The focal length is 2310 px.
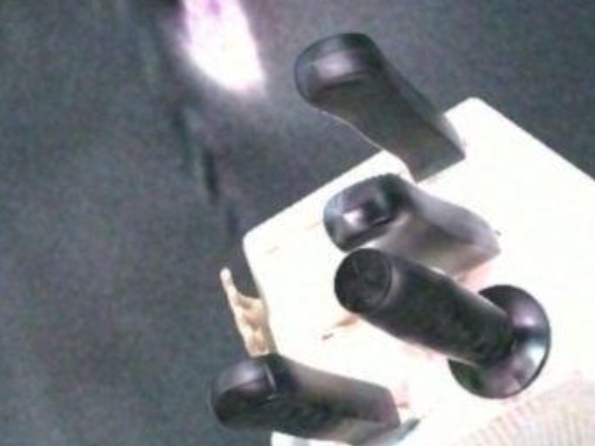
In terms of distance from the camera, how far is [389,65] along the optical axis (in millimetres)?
471

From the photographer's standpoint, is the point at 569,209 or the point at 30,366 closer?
the point at 569,209

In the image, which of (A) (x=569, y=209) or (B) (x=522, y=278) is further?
(A) (x=569, y=209)

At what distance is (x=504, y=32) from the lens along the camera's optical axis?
68.0cm

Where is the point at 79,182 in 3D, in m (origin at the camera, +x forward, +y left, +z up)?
(0.656, 0.062, 0.011)

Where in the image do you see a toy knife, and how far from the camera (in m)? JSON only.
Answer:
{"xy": [424, 133], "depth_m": 0.486}

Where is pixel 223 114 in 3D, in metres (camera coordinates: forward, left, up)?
(0.667, 0.022, 0.031)

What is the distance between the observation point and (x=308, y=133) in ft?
2.176

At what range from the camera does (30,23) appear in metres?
0.686

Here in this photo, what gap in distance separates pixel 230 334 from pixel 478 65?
114 mm

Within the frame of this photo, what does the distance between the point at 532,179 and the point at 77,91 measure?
0.667ft

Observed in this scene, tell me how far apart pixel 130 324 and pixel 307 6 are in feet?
0.387

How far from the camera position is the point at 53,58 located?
0.679 m

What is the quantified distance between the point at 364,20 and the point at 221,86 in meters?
0.048

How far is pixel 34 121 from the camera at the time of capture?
668mm

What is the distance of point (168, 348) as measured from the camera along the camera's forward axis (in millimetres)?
628

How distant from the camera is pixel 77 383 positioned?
2.044 ft

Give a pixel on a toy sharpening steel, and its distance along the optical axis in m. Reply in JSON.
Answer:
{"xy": [380, 291], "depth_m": 0.436}

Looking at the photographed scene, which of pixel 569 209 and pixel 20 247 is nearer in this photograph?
pixel 569 209
